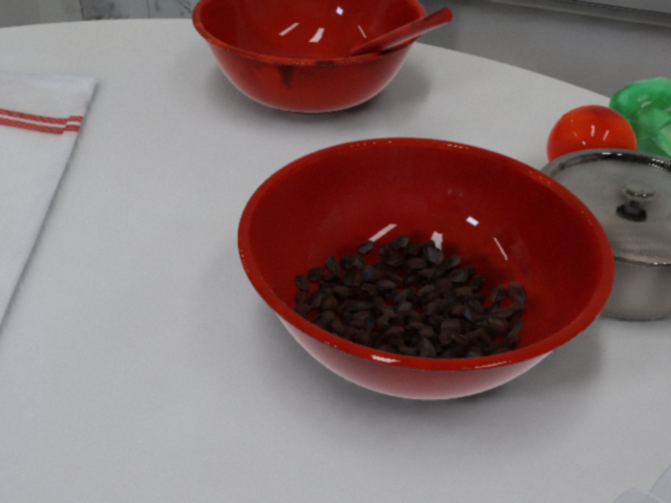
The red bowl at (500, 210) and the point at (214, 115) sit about 22.9 cm from each other.
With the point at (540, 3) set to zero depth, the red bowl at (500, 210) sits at -83.4 cm.
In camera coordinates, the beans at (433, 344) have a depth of 34.9 cm.
